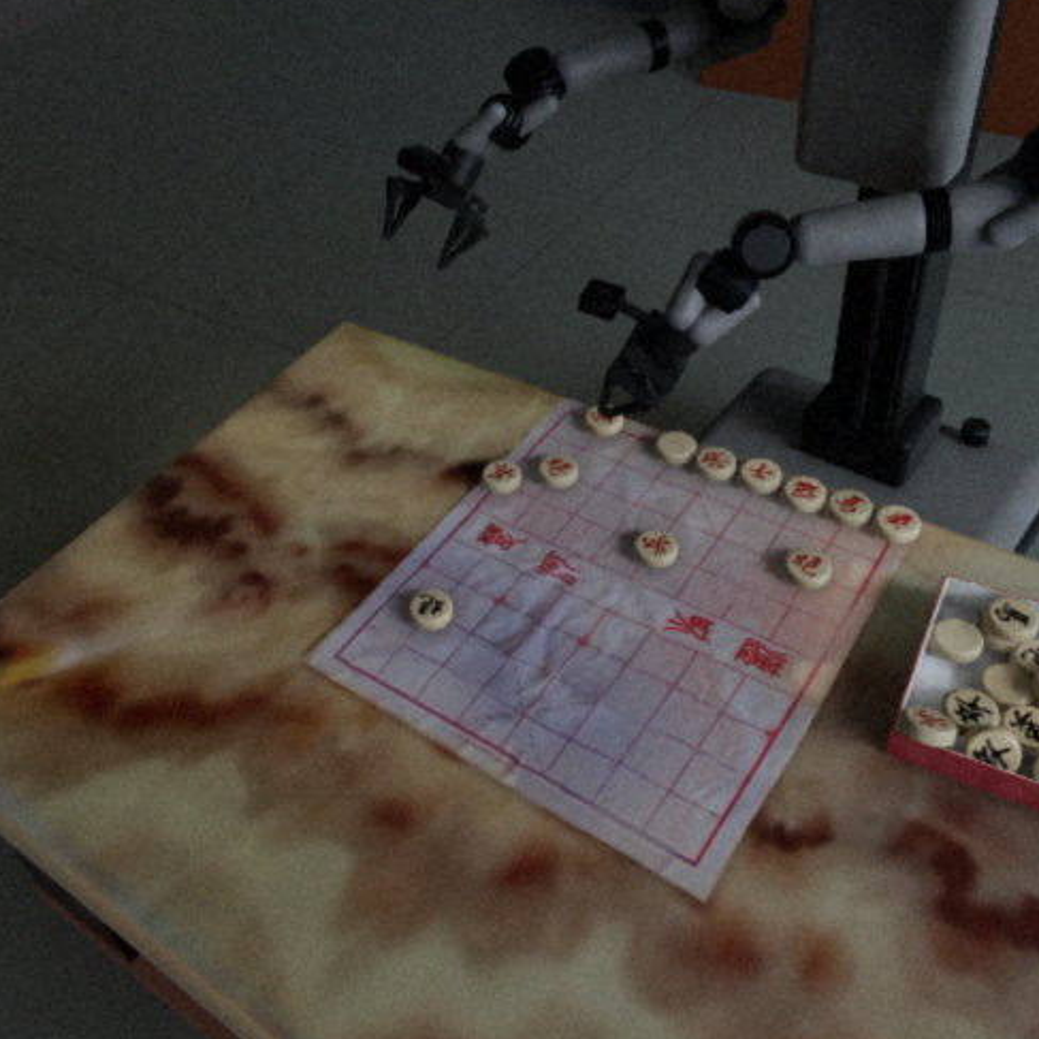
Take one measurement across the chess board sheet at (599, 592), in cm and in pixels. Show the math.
Actual size ~ 44.7 cm
Opposite edges: (456, 507), (812, 718)
Apparent size = sqrt((812 - 456)**2 + (718 - 507)**2) = 414 px
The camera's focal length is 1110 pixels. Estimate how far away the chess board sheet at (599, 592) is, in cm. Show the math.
Distance = focal length * actual size / apparent size = 1110 * 44.7 / 414 = 119.8 cm
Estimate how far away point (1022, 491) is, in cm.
157.2
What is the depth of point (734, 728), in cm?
102.0
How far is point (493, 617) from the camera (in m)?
1.154
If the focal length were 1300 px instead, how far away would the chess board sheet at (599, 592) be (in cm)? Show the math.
Distance = focal length * actual size / apparent size = 1300 * 44.7 / 414 = 140.4 cm
